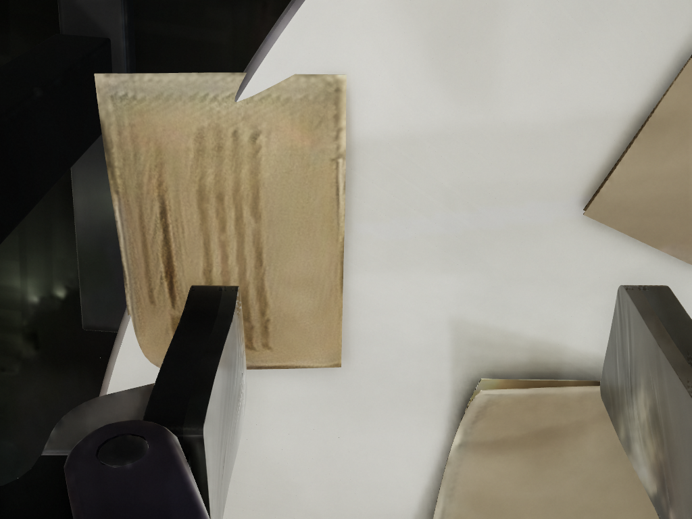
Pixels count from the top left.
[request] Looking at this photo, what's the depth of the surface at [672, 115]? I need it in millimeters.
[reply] Close to 151 mm.
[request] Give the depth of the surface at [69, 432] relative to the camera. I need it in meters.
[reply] 0.095 m.
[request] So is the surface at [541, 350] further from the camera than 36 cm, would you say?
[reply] No
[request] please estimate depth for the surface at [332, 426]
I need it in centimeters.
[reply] The camera is 18.7 cm from the surface at [332, 426].
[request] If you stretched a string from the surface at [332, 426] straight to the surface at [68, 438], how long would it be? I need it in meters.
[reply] Approximately 0.099 m.
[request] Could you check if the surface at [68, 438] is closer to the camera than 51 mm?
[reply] No
